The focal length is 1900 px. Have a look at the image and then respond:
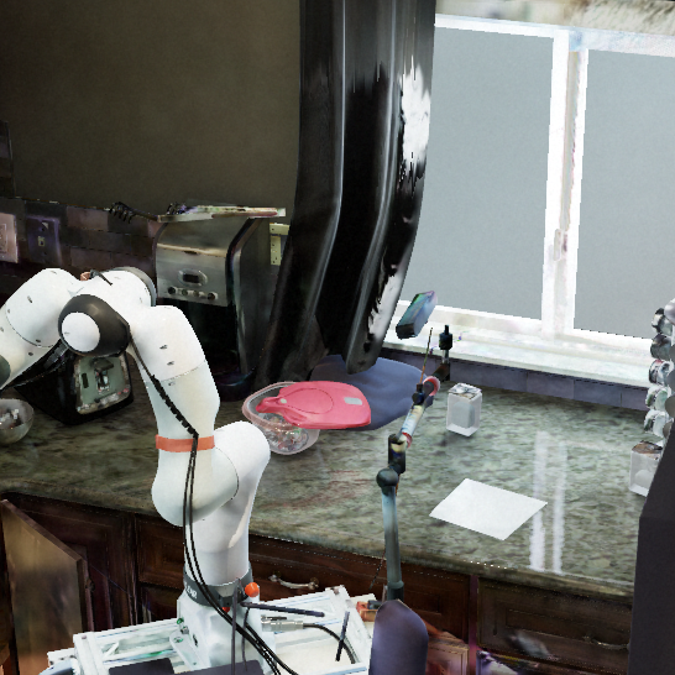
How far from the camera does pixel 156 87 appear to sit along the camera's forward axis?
12.938 ft

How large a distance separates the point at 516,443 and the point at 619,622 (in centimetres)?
51.4

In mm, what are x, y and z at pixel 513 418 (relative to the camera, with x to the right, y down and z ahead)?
(360, 166, 3886)

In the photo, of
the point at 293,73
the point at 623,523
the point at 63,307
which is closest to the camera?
the point at 63,307

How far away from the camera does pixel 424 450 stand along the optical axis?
12.404ft

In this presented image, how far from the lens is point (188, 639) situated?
130.99 inches

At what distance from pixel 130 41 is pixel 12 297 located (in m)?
0.91

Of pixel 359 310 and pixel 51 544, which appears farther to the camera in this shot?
pixel 359 310

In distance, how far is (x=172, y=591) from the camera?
3.74 m

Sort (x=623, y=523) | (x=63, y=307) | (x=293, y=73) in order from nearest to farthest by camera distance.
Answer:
(x=63, y=307) → (x=623, y=523) → (x=293, y=73)

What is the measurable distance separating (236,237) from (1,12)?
0.70 m

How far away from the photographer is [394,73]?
12.041 ft

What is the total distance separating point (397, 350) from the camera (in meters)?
4.04

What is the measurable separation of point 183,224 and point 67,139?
37.6 centimetres

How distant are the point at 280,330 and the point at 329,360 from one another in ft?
0.40

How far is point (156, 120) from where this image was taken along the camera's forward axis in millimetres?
3980

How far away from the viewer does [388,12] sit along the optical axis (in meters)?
3.64

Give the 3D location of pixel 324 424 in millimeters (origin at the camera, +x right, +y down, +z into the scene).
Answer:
(-25, 169, 3683)

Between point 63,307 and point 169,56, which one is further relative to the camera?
point 169,56

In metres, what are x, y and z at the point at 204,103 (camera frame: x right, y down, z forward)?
(-0.274, -0.483, 3.924)

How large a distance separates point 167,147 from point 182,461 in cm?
106.9

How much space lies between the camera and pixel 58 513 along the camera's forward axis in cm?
373.5

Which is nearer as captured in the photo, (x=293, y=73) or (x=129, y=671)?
(x=129, y=671)
